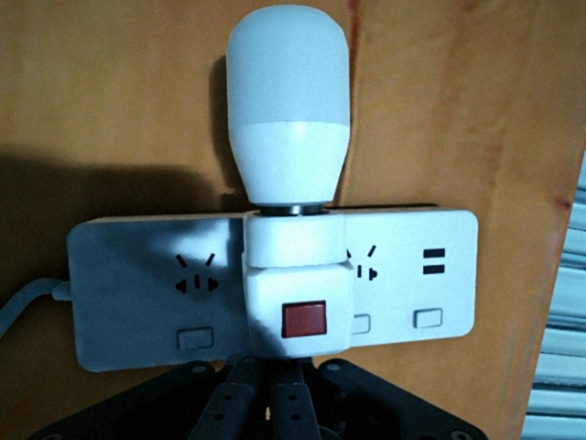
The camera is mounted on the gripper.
Prompt: If I'm looking through this camera, how far away is the white bulb holder at <306, 312> in centimetres? A rough figure will do.
Response: 13 cm.

Prompt: Does the camera see the point at <262, 76> at a greater distance than the point at <532, 392>? (Y/N)
Response: N.

Prompt: Guess how far the point at <296, 238> is from the lens. In centimetres, please. A rough figure will do.
Response: 13 cm.

Prompt: Is the distance from the camera to the point at <294, 92> smaller than the distance from the camera to the point at <225, 348>? (Y/N)
Response: Y.

Prompt: For this photo, is the point at <349, 268> or the point at <148, 362> closer to the camera?
Response: The point at <349, 268>.

